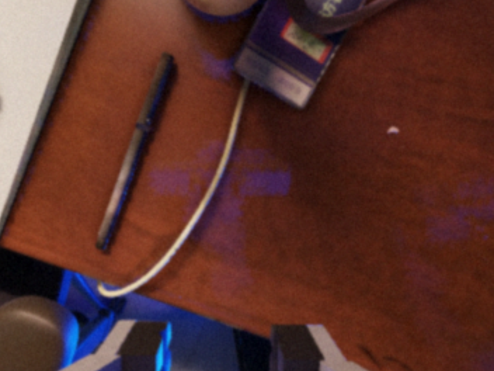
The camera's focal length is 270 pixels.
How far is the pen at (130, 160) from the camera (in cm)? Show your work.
Actual size ≈ 14.6 cm
Opposite edges: (98, 248), (169, 54)
Apparent size = √((169 - 98)² + (248 - 54)²) = 207 px
Depth = focal length × actual size / apparent size = 270 × 14.6 / 207 = 19.0 cm
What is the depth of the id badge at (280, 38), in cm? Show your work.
Actual size ≈ 5.9 cm
Opposite edges: (254, 22), (328, 66)
Apparent size = √((328 - 254)² + (66 - 22)²) = 86 px
Depth = focal length × actual size / apparent size = 270 × 5.9 / 86 = 18.5 cm
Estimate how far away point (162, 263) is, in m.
0.20
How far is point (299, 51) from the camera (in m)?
0.18
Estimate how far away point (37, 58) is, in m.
0.18
